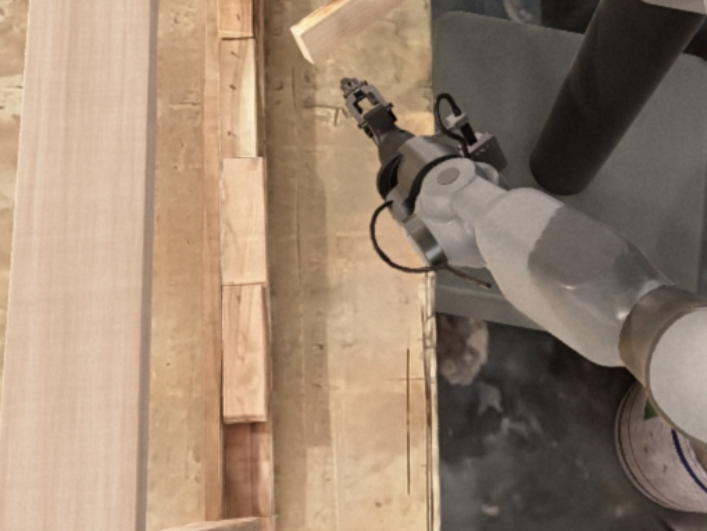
Camera distance of the point at column 321, row 345? -> It's roughly 113.8cm from the lens.
Find how much deeper the point at column 578, row 459 is than the light wood block at column 328, row 25 in this image. -> 72.5cm more distance.
How far from the camera would you say the point at column 42, row 88 is? -> Maybe 53.9cm.
Compare the depth of the point at column 259, row 227 and the point at column 560, row 327. Which is farther? -> It would be the point at column 259, row 227.
